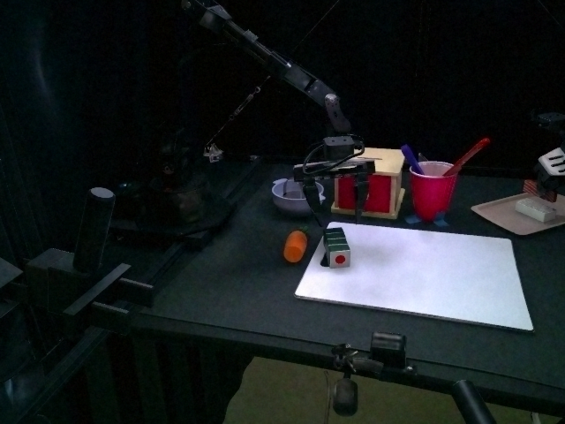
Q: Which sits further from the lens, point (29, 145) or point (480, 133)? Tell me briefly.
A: Looks like point (480, 133).
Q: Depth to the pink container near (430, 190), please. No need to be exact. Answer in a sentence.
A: It's roughly 38 inches from the lens.
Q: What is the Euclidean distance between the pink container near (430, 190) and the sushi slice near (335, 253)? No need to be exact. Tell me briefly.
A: About 11 inches.
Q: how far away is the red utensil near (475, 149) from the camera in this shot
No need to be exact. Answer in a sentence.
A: It's about 34 inches away.
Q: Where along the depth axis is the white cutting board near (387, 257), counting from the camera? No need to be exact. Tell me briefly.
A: 35 inches or so.
